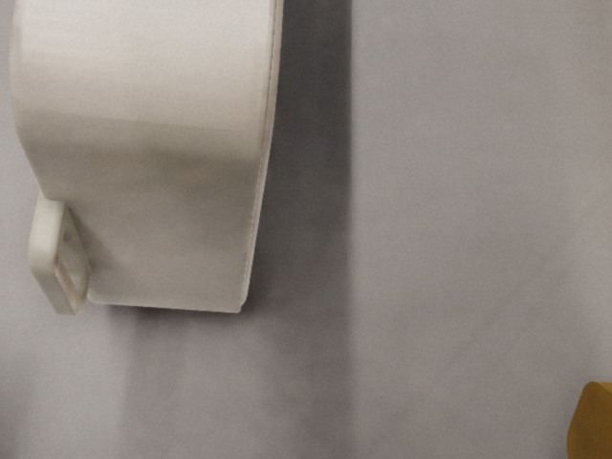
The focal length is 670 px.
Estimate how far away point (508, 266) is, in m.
0.143
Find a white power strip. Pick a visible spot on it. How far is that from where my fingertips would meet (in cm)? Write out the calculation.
Where the fingertips would meet: pixel (249, 395), depth ≈ 9.6 cm
White power strip: pixel (143, 130), depth ≈ 7.1 cm
Forward = object depth − fingertip depth = 7.1 − 9.6 = -2.5 cm
Right of the fingertips ≈ -0.9 cm
Down from the fingertips ≈ -3.4 cm
Total distance = √(forward² + right² + down²) = √((-2.5)² + (-0.9)² + (-3.4)²) = 4.3 cm
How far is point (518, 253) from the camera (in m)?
0.145
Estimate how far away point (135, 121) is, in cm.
7.1
